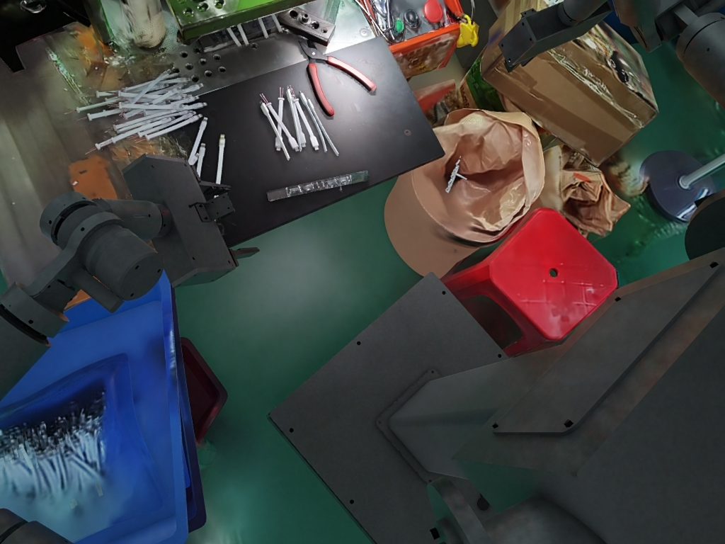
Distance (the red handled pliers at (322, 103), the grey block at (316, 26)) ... 5.7 inches
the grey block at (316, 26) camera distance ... 43.6 inches
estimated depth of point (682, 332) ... 20.7 inches
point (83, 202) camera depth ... 24.4 inches
